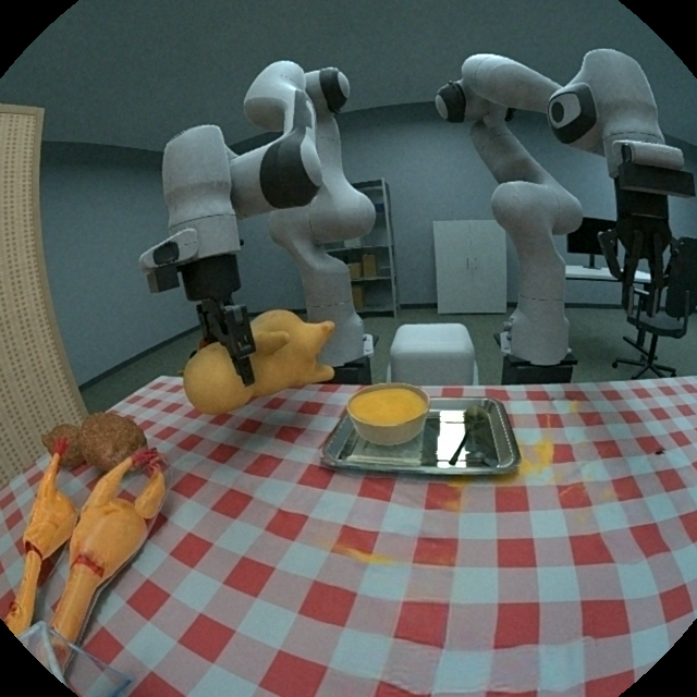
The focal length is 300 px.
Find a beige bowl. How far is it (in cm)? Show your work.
Position in the image: (412, 427)
Edge pixels: (348, 414), (428, 414)
Apparent size = 428 - 348 = 80 px
True size ≈ 10.4 cm
Distance = focal length · true size / apparent size = 300 · 10.4 / 80 = 39.0 cm
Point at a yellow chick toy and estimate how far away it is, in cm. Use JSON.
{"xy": [212, 394], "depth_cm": 33.6}
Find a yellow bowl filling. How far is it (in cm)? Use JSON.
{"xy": [358, 408], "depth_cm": 41.3}
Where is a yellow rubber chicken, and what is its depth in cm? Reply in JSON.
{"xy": [118, 493], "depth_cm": 24.2}
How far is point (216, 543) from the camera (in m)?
0.262
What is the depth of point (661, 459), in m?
0.241
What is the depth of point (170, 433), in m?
0.479
